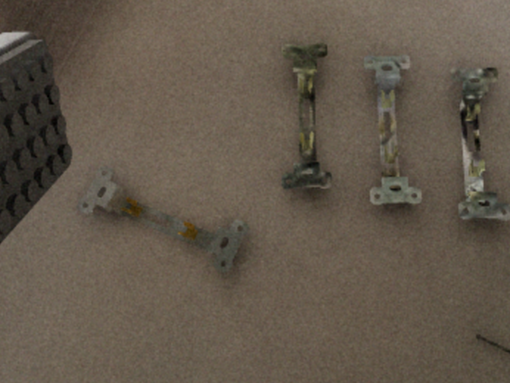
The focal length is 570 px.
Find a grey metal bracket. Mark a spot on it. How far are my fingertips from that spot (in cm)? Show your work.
Where the fingertips would meet: pixel (318, 75), depth ≈ 10.4 cm
Grey metal bracket: pixel (183, 227), depth ≈ 36.1 cm
Ahead = object depth − fingertip depth = 36.1 − 10.4 = 25.7 cm
Right of the fingertips ≈ -8.5 cm
Down from the fingertips ≈ 7.3 cm
Straight-line distance = √(ahead² + right² + down²) = √(25.7² + (-8.5)² + 7.3²) = 28.0 cm
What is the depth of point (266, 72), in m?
0.41
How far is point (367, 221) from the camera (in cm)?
36.1
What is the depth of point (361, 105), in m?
0.40
